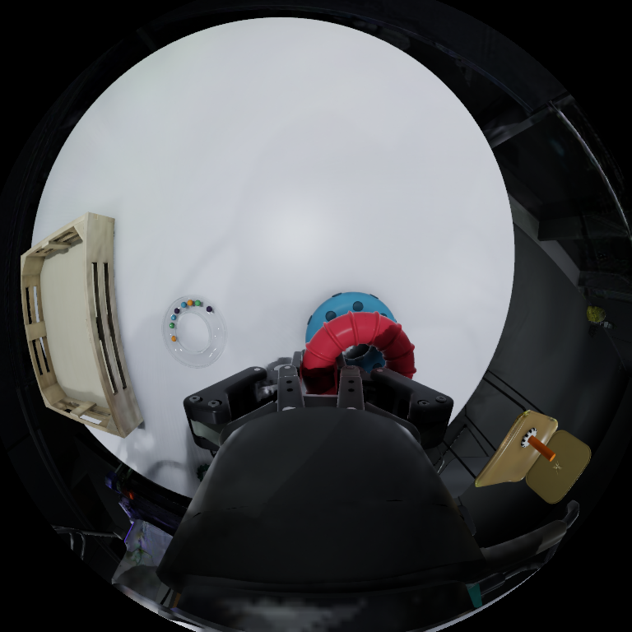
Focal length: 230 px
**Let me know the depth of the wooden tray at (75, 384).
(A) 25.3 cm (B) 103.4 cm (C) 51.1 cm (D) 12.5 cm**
A

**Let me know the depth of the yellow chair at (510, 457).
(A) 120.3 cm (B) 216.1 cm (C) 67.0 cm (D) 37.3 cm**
C

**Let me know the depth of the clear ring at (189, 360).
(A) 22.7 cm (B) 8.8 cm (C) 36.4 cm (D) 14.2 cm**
A

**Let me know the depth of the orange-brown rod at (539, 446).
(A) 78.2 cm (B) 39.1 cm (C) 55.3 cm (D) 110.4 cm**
C

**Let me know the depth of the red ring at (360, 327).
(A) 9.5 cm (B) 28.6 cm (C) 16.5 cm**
C

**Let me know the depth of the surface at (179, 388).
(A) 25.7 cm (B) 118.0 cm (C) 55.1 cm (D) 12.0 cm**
A

